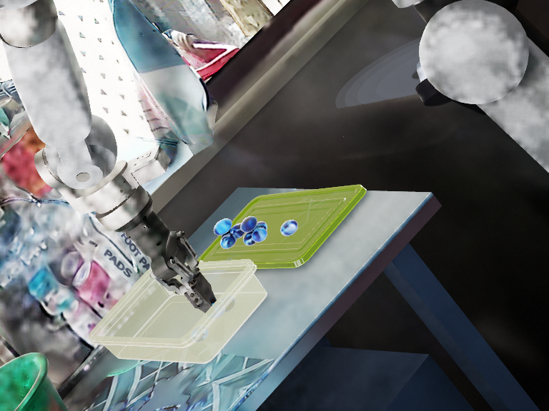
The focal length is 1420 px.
What distance separates the spot at pixel (12, 53) from the camera in feet? Roughly is fine. Leave out the unit. 5
What distance separates the spot at pixel (114, 245) from the camera in feet? Roughly is fine. Leave out the unit. 7
What distance separates the spot at pixel (81, 144) from the camera in feet? Roughly is fine. Leave out the unit. 6
What distance separates the spot at pixel (3, 321) from the camera in feet? Roughly is fine. Leave out the unit. 7
What distance separates the spot at pixel (432, 93) from the camera in feet? Roughly is fine. Leave out the unit. 8
What distance separates the spot at pixel (81, 350) from the camera in feet? Roughly is fine. Leave out the unit. 7
Estimate how far from the lens the spot at pixel (65, 239) is. [feet] Roughly is fine. Leave out the unit. 7
What is the true 3D distance from the spot at pixel (12, 53) to the spot at pixel (81, 350) in feet? Roughly is fine. Leave out the unit. 2
